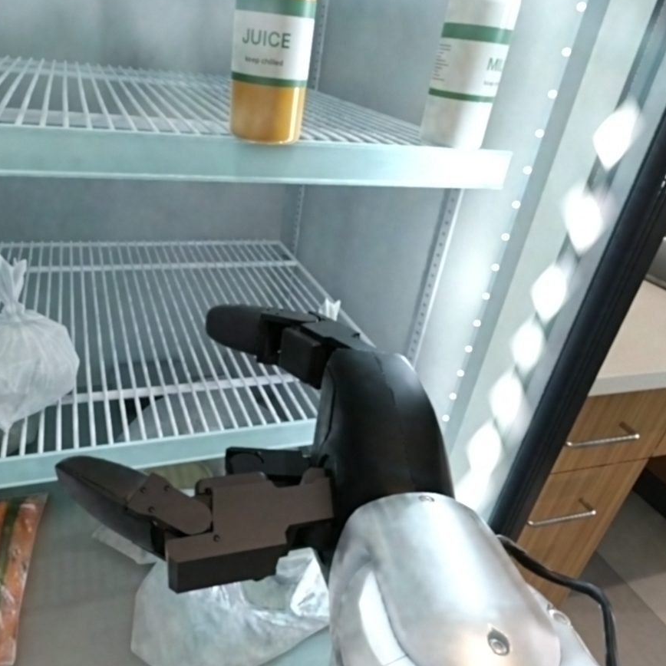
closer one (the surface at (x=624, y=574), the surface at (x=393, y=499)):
The surface at (x=393, y=499).
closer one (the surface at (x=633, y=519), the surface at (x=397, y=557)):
The surface at (x=397, y=557).
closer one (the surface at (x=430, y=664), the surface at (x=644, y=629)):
The surface at (x=430, y=664).
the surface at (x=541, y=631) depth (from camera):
11.7 centimetres.
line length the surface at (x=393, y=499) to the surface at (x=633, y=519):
193.5 centimetres.
